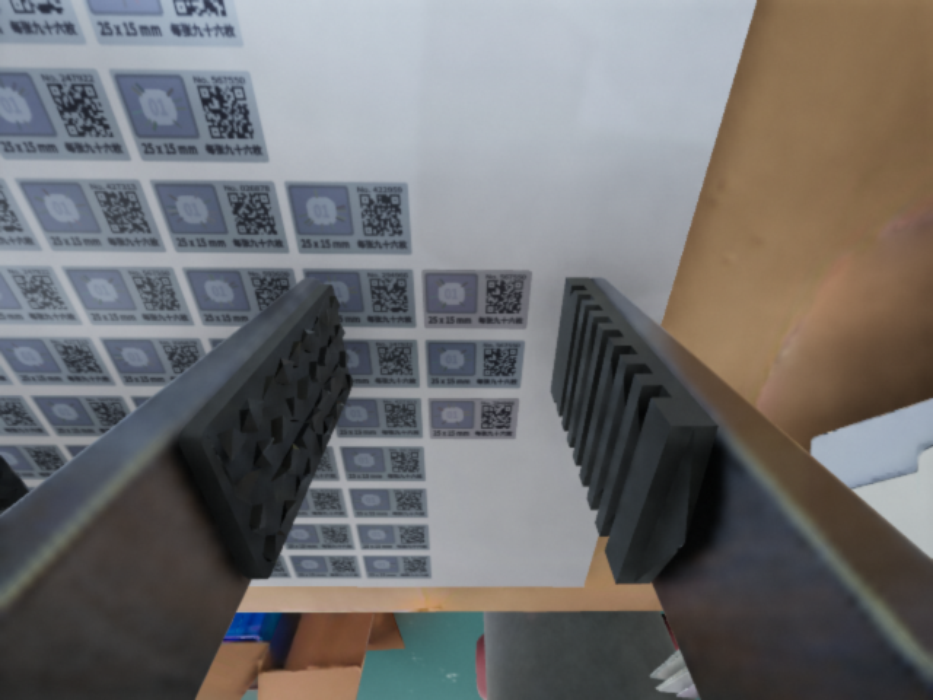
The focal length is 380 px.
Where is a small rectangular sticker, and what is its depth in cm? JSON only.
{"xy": [458, 304], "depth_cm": 9.0}
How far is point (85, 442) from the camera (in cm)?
11.1
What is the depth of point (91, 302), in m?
0.090
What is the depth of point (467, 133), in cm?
7.3
